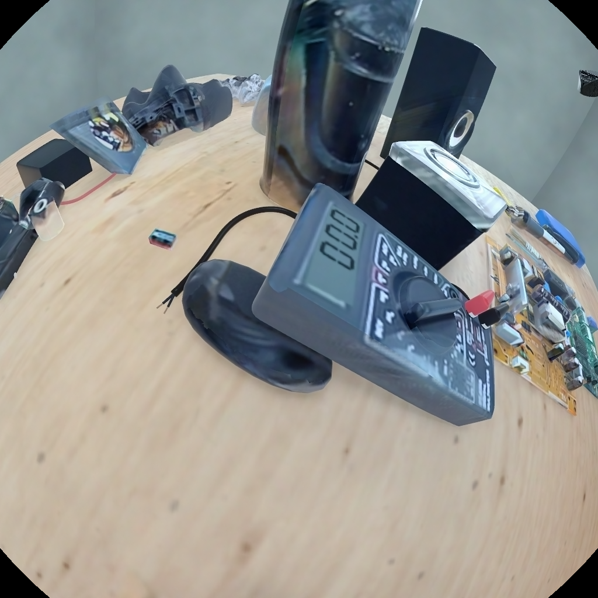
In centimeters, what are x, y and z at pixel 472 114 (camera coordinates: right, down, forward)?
(18.0, -19.3, 19.1)

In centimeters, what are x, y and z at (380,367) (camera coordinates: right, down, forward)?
(2.8, 2.4, 8.8)

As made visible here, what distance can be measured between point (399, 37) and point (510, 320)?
7.35 inches

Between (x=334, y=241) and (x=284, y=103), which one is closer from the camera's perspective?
(x=334, y=241)

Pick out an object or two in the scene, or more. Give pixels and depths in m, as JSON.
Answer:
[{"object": "red plug", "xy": [484, 302], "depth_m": 0.111}, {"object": "soldering iron", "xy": [519, 218], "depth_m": 0.263}, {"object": "multimeter", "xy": [322, 287], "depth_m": 0.082}, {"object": "tall black speaker", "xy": [443, 82], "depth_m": 0.173}, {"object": "orange circuit board", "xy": [528, 335], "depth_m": 0.155}, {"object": "blue-grey wedge", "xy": [86, 128], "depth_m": 0.124}]

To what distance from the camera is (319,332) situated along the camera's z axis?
85 millimetres

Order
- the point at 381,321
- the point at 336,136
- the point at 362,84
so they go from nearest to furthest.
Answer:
the point at 381,321, the point at 362,84, the point at 336,136

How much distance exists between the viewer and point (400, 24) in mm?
77

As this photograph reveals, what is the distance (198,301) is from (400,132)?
27.9cm

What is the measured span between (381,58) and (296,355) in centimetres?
15.0

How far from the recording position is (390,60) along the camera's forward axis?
9.6cm

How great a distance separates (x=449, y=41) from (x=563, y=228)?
1.426 ft

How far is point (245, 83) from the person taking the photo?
0.322 meters

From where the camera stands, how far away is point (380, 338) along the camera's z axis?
0.082 metres

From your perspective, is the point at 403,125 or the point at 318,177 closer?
the point at 318,177

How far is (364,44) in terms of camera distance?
0.086 meters

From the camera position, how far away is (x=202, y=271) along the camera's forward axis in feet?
0.359

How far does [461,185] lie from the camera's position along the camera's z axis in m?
0.126
